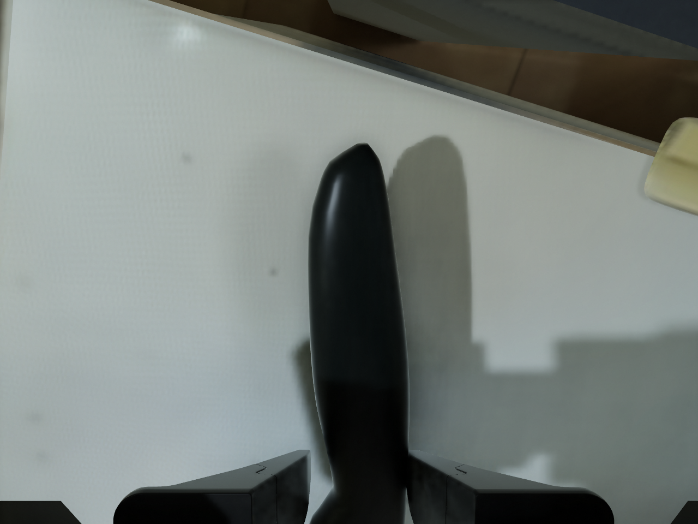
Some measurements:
<question>Tell me the distance from the viewpoint to the black handled knife seen at <354, 396>. No need to be exact. Answer in a sentence.</question>
<answer>In camera coordinates, the black handled knife seen at <354, 396> has a depth of 6 inches.</answer>
<question>From where this photo was taken, how far away is the spot at pixel <457, 11>? No need to be exact. Answer in a sentence.</question>
<answer>Seen from the camera, the spot at pixel <457, 11> lies at a depth of 11 inches.</answer>
<question>Tell me the distance from the viewpoint to the spot at pixel <373, 397>. No need to be exact. Answer in a sentence.</question>
<answer>From the viewpoint of this photo, the spot at pixel <373, 397> is 7 inches away.</answer>
<question>Find which of the spot at pixel <686, 174> and the spot at pixel <23, 513> lies farther from the camera. Answer in a sentence.</question>
<answer>In this photo, of the spot at pixel <686, 174> and the spot at pixel <23, 513>, the more distant one is the spot at pixel <686, 174>.</answer>
<question>Give the depth of the spot at pixel <321, 400> relative to the camera. No need to be exact. Answer in a sentence.</question>
<answer>The image puts the spot at pixel <321, 400> at a depth of 7 inches.</answer>
<question>Along the viewing direction, how far away is the spot at pixel <435, 508>? No need to be exact. Answer in a sentence.</question>
<answer>In camera coordinates, the spot at pixel <435, 508> has a depth of 6 inches.</answer>
<question>I need to know: is the spot at pixel <358, 341> over 8 inches from the camera?</question>
<answer>No.</answer>
<question>What is the Euclidean distance between the spot at pixel <23, 513> and the spot at pixel <435, 508>? No need to be exact. Answer in a sentence.</question>
<answer>The vector from the spot at pixel <23, 513> to the spot at pixel <435, 508> has a length of 4 inches.</answer>
